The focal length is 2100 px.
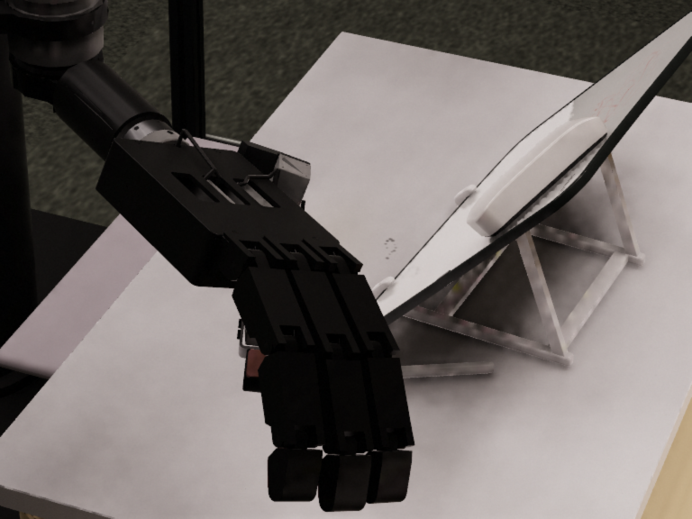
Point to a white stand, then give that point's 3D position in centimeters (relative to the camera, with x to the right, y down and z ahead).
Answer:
(587, 302), at (20.9, 3.7, 182.0)

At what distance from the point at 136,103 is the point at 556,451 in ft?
1.518

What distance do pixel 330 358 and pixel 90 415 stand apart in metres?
0.460

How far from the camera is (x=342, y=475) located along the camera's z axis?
4.139 ft

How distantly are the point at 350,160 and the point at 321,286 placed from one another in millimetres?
724

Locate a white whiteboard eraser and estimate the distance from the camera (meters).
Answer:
(532, 167), 1.586 meters

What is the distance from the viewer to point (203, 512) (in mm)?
1600

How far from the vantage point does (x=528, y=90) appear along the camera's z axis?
2141mm

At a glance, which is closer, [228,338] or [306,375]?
[306,375]

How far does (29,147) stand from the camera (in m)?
3.331

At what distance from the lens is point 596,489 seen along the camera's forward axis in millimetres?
1631

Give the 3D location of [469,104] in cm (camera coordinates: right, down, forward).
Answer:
(12.5, -15.6, 211.7)

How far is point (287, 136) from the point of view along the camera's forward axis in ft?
6.751

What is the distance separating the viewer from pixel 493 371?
1747 mm

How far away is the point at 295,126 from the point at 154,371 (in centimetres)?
41.4

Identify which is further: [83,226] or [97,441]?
[83,226]

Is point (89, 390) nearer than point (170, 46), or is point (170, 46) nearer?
point (89, 390)

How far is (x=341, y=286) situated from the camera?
51.96 inches

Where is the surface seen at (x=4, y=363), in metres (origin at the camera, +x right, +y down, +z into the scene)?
(-0.297, 0.091, 1.832)
